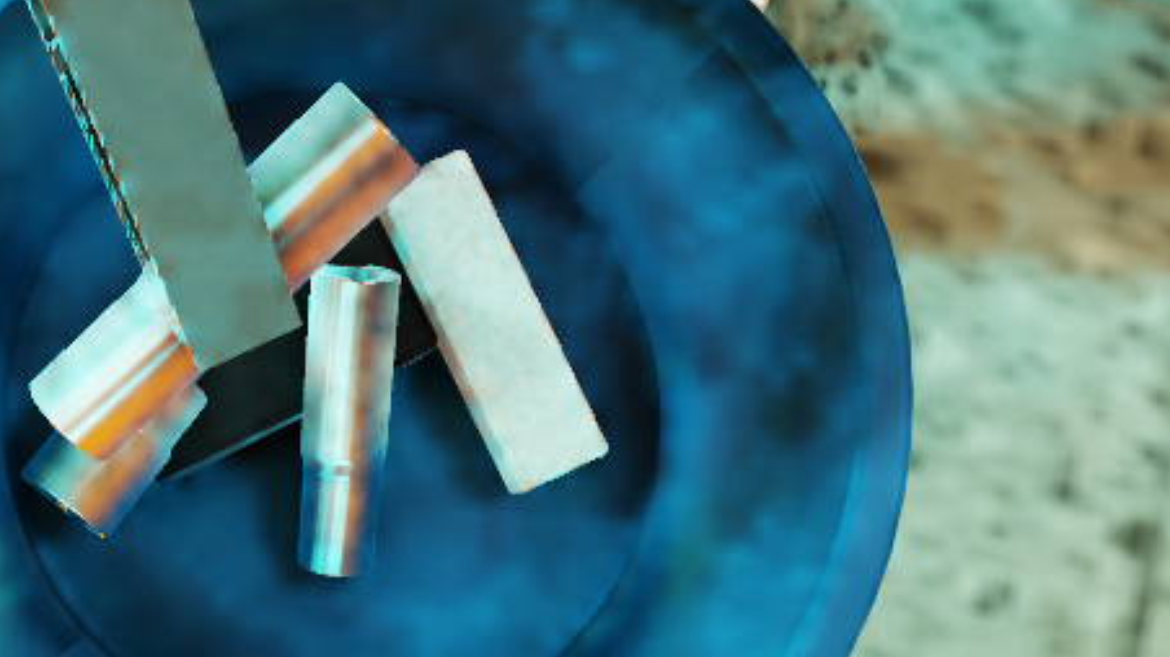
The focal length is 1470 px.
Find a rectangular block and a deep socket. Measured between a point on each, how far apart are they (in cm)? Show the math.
Rectangular block: at (516, 407), depth: about 38.0 cm
Deep socket: at (358, 342), depth: about 35.7 cm
Gap across the image: about 4.3 cm
Depth gap = 38.0 - 35.7 = 2.3 cm
Total distance = sqrt(gap across the image^2 + depth gap^2) = sqrt(4.3^2 + 2.3^2) = 4.9 cm
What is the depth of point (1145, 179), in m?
0.439
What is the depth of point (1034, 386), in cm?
42.7
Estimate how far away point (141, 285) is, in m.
0.272
